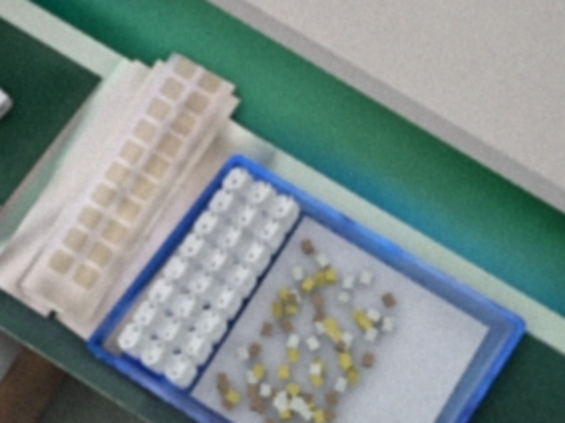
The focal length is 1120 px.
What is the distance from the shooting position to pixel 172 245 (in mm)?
1421

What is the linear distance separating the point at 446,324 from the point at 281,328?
8.26 inches

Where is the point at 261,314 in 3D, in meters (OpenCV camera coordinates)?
(-0.027, 0.131, 1.420)

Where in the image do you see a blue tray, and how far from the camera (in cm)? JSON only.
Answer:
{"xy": [464, 394], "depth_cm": 141.2}

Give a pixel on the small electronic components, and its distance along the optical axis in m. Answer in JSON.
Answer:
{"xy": [347, 370], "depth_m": 1.389}

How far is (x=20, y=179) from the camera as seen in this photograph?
1459 mm

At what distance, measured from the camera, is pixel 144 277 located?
1.405 m

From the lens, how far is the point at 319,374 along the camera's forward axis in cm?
138.4

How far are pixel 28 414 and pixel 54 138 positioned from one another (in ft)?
2.416

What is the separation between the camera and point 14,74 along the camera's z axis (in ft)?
4.901

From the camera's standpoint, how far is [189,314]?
1.376m

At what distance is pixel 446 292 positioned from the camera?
1441 mm

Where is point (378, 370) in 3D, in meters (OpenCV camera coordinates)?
(0.121, 0.200, 1.409)

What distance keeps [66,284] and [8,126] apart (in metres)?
0.232

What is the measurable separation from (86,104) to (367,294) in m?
0.447

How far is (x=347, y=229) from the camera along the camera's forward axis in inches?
56.75
